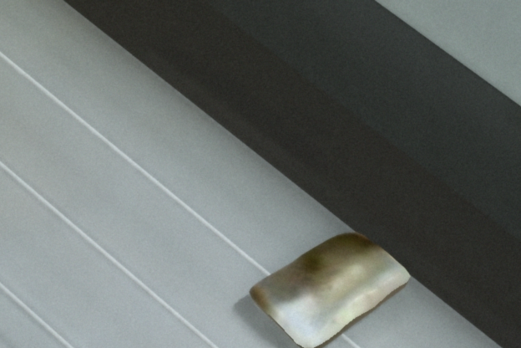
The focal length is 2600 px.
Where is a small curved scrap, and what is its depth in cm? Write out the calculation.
Location: (363, 269)
Edge pixels: (276, 325), (381, 247)
Size in the image = √((381 - 276)² + (325 - 247)²) = 131 px
True size ≈ 3.0 cm
Distance from the camera = focal length × true size / size in the image = 2600 × 3.0 / 131 = 59.5 cm
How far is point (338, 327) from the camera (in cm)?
56.8
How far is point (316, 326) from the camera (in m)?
0.567
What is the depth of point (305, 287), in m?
0.573
